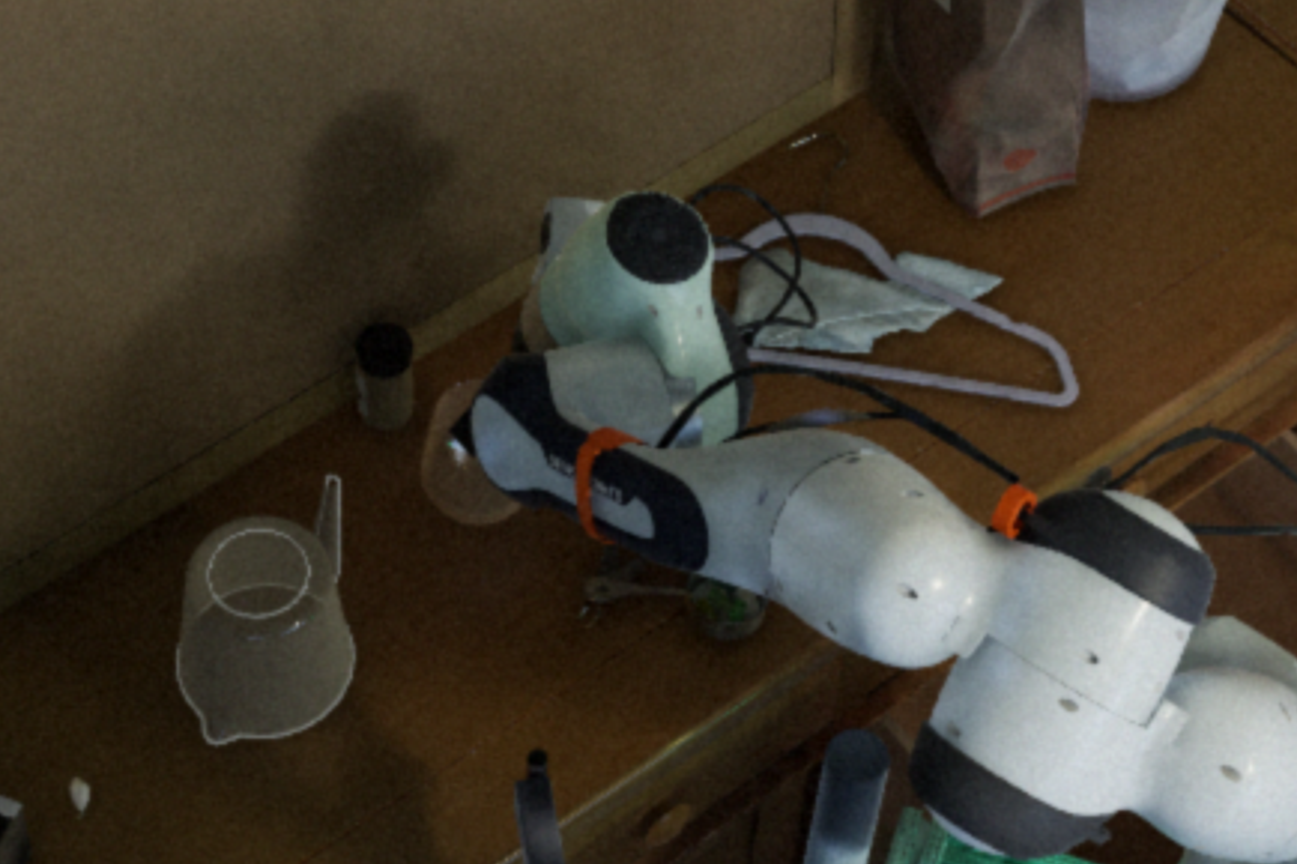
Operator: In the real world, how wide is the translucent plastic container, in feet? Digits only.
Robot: 0.4
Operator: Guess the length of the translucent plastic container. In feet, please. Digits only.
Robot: 0.5
